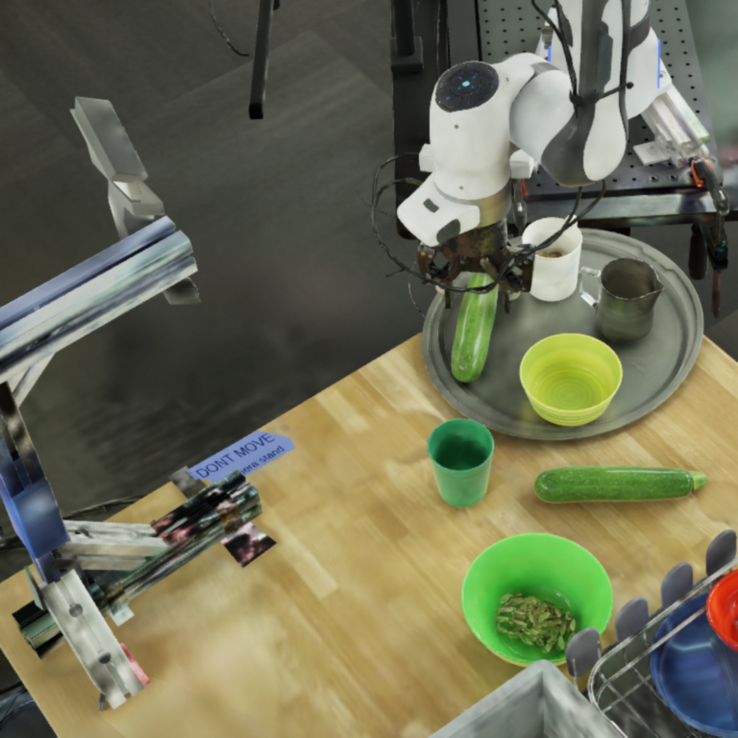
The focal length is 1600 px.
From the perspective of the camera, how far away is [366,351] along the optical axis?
3.003 meters

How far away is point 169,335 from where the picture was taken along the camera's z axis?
10.056 ft

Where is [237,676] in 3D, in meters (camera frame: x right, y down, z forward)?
(-0.141, 0.331, 1.722)

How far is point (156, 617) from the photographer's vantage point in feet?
5.833

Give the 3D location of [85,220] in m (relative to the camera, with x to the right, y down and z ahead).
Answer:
(-0.582, -0.304, 3.287)

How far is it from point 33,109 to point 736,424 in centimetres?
211.2

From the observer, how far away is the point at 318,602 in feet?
5.823

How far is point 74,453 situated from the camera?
290.0cm

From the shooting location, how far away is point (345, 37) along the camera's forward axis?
3.601 metres

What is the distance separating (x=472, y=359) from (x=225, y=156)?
1.572 m

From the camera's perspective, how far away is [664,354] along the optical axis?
6.435 ft

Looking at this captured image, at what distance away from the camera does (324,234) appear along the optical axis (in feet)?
10.523

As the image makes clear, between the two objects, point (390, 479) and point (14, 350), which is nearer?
point (14, 350)

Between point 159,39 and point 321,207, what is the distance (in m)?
0.686

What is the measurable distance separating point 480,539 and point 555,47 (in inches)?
27.33

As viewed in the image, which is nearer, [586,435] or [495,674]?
[495,674]

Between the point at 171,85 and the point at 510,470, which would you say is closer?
the point at 510,470
